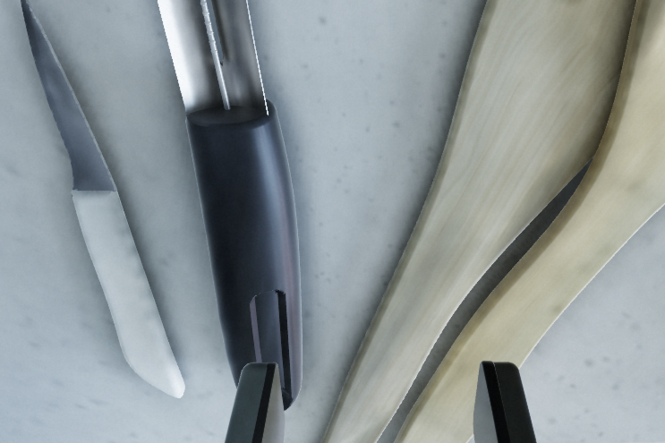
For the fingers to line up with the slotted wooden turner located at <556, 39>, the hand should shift 4.4 cm to the right.
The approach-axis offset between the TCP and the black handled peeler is 5.3 cm.
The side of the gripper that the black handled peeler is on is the left.
